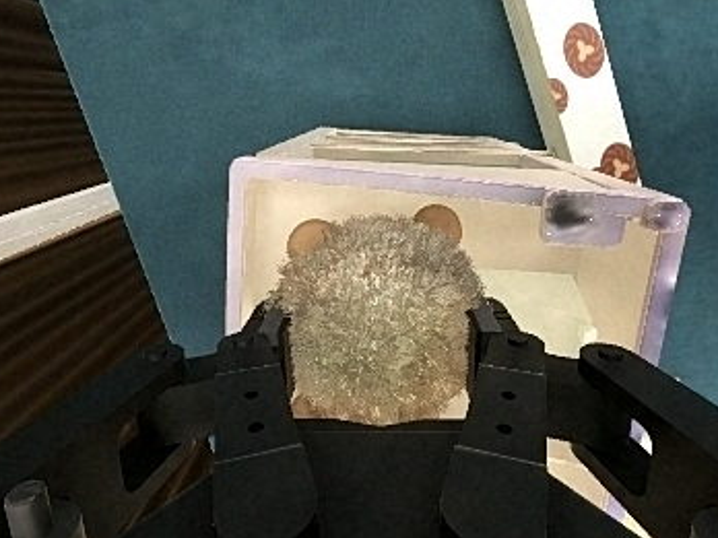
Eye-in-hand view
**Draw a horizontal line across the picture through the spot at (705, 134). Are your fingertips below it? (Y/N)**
Y

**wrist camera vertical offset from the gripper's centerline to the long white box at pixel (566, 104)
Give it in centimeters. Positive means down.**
-6.7

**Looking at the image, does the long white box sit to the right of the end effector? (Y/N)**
Y

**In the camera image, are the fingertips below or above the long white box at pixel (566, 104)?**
below

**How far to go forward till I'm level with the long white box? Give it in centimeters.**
19.3

